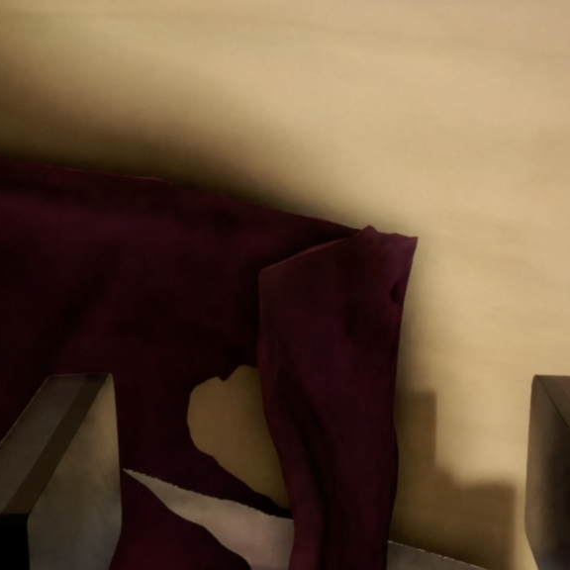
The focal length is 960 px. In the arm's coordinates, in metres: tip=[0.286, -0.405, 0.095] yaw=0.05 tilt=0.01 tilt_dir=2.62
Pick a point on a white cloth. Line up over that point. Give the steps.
White cloth: pixel (252, 535)
Where the gripper would land: (319, 377)
Offset right in the image ≈ -0.012 m
Offset up in the image ≈ -0.034 m
Image right, in the arm's axes = (cos(yaw), sin(yaw)) = (cos(0.05), sin(0.05)) = (0.999, 0.050)
Image up, in the arm's axes = (-sin(yaw), cos(yaw)) = (-0.050, 0.999)
Move = offset right × image right + offset up × image up = -0.012 × (0.999, 0.050) + (-0.034) × (-0.050, 0.999) = (-0.010, -0.035) m
Goal = tip + move = (0.286, -0.405) + (-0.010, -0.035) = (0.276, -0.440) m
Distance to move = √((-0.010)² + (-0.035)²) = 0.036 m
Lined up already (within 0.02 m)? 0.036 ≥ 0.02, so no
